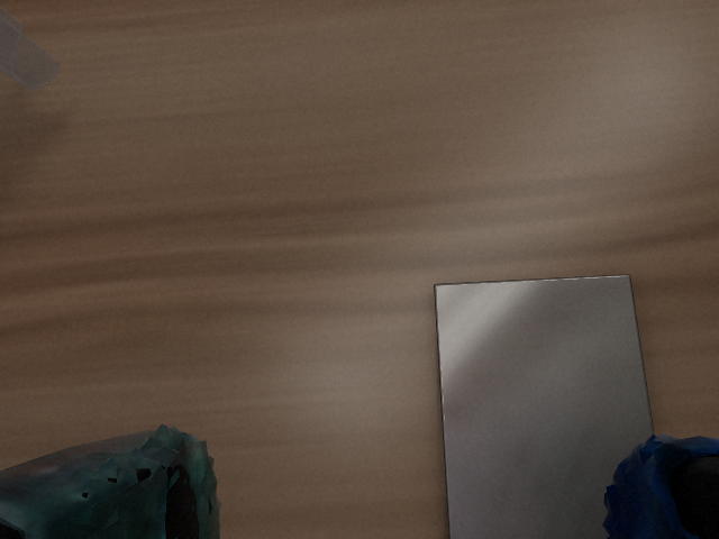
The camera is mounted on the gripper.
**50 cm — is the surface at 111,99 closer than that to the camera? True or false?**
True

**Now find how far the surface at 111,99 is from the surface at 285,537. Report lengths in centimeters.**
As the crow flies, the surface at 285,537 to the surface at 111,99 is 11.8 cm.

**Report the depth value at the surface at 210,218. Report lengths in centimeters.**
The camera depth at the surface at 210,218 is 20.2 cm.

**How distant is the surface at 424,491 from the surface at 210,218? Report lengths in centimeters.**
The direct distance between the surface at 210,218 and the surface at 424,491 works out to 8.1 cm.

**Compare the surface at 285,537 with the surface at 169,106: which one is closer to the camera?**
Between the surface at 169,106 and the surface at 285,537, the nearer to the camera turns out to be the surface at 285,537.

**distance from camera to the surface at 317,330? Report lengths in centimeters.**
Measured from the camera, the surface at 317,330 is 19.0 cm away.

